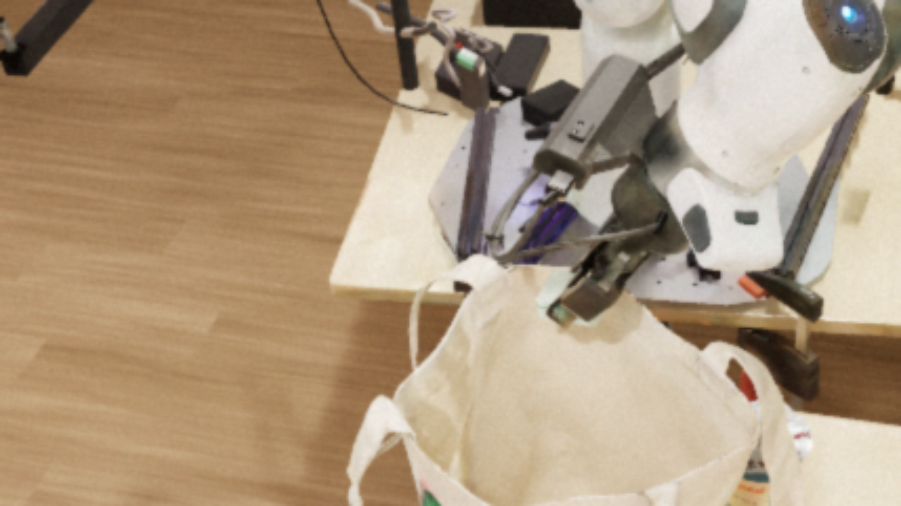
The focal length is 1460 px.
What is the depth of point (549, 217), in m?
1.723
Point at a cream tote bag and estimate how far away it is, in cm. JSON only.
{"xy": [519, 402], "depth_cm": 133.9}
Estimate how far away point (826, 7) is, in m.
0.910
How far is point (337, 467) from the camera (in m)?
2.610
